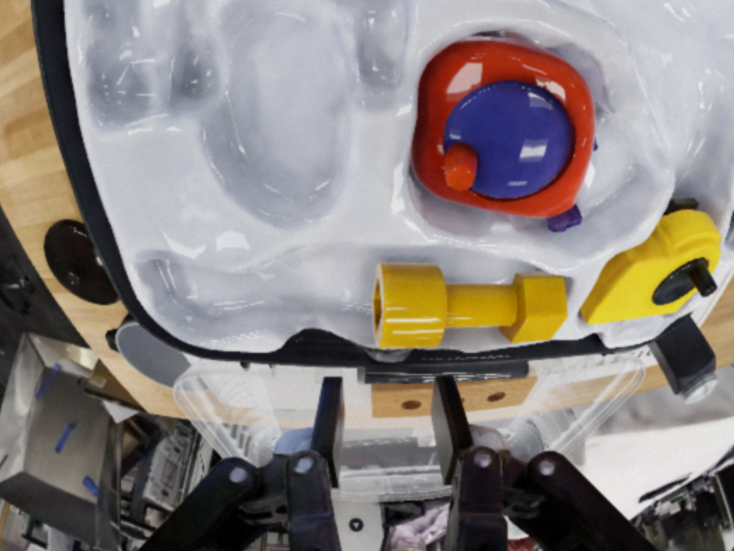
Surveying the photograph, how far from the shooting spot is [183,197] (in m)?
0.100

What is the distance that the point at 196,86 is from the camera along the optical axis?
3.41 inches

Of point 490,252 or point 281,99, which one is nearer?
point 281,99

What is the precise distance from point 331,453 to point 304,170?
0.083m

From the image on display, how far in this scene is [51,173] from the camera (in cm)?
25.1

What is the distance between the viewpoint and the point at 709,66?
77mm

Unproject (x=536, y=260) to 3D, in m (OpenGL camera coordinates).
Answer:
(0.055, 0.004, -0.110)

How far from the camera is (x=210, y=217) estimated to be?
103mm

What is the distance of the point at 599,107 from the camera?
3.41 inches

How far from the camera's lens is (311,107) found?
0.088 metres

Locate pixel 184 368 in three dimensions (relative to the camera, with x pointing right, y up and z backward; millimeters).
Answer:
(-217, -114, -392)

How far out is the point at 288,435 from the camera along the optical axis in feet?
0.356

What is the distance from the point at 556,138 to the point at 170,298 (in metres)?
0.149

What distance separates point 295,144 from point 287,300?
2.53 inches

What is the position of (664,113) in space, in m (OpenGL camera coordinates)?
(0.103, 0.055, -0.088)

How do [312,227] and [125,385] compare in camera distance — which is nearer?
[312,227]

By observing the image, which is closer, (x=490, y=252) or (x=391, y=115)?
(x=391, y=115)

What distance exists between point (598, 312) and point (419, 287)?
0.076 m

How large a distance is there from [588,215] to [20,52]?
416 mm

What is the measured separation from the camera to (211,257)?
11.2cm

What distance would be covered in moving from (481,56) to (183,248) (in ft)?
0.343
